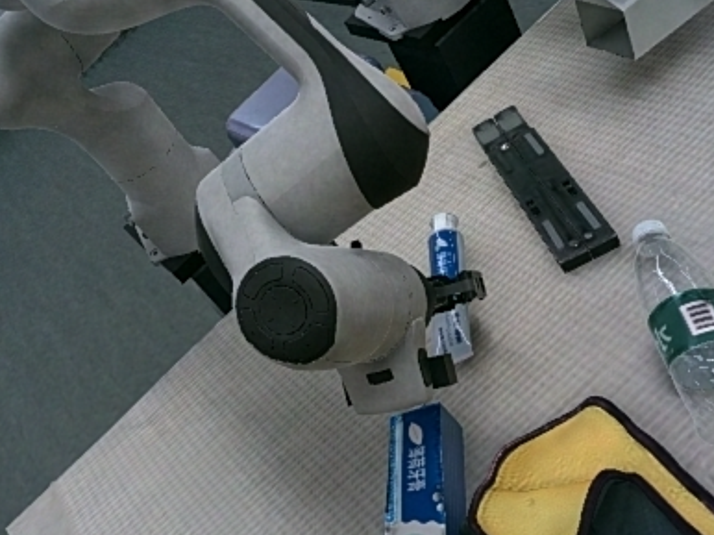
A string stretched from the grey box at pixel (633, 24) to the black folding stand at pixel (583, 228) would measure 22.6 cm.
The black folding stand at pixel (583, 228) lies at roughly 83.9 cm from the camera.
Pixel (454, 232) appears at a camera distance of 89.3 cm.
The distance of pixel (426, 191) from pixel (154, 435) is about 44.2 cm.
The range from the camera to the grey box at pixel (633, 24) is 88.2 cm.
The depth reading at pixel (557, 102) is 101.3 cm.
